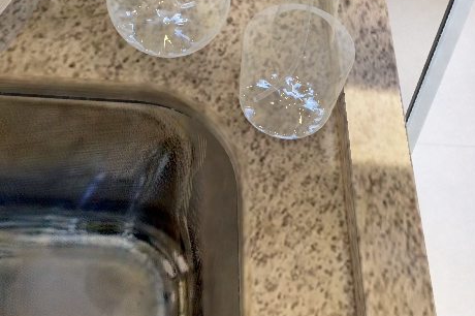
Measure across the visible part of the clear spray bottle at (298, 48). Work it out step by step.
True size ≈ 8.4 cm
Edges: (243, 34), (354, 62)
Size in pixels = √((354 - 243)² + (62 - 34)²) = 114 px
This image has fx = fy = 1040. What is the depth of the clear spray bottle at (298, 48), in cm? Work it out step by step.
Distance = focal length × true size / size in pixels = 1040 × 8.4 / 114 = 76.6 cm
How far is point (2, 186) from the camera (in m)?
0.89
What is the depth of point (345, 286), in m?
0.73
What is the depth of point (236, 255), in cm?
75.6
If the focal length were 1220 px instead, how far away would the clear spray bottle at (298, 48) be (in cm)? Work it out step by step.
Distance = focal length × true size / size in pixels = 1220 × 8.4 / 114 = 89.9 cm
